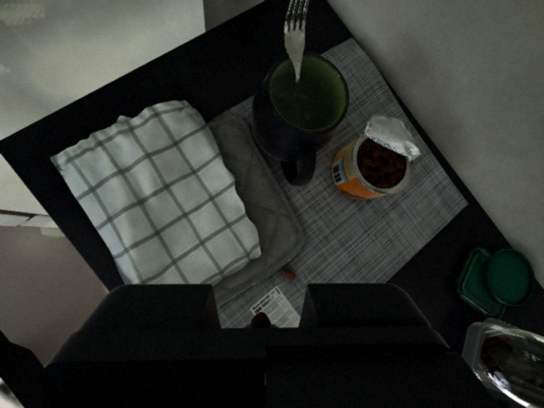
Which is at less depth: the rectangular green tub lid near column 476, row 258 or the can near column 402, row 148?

The can.

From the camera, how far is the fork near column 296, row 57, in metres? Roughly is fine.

Around 0.25 metres.

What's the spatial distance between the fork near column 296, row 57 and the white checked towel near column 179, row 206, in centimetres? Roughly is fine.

Around 20 centimetres.

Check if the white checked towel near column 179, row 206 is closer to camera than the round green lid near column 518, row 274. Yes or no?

Yes.

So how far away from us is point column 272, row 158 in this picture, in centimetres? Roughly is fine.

Around 35 centimetres.

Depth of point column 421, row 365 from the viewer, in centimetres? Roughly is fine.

Around 4 centimetres.

